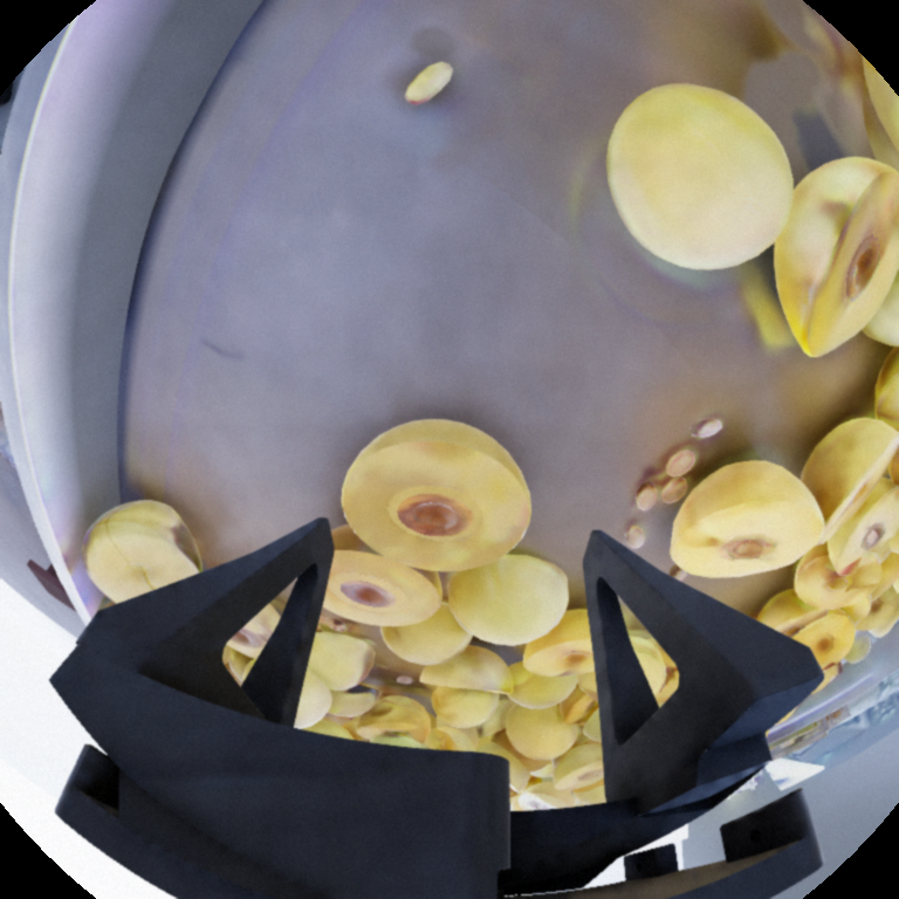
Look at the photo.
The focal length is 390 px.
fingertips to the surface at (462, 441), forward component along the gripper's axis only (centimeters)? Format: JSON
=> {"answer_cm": 0.9}
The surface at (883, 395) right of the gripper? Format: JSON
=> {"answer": true}
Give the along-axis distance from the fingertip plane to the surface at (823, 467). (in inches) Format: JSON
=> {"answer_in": 0.7}
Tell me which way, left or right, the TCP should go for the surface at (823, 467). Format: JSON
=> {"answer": "right"}
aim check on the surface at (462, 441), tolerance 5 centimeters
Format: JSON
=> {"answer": true}
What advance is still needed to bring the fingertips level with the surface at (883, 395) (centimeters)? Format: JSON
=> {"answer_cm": 1.9}
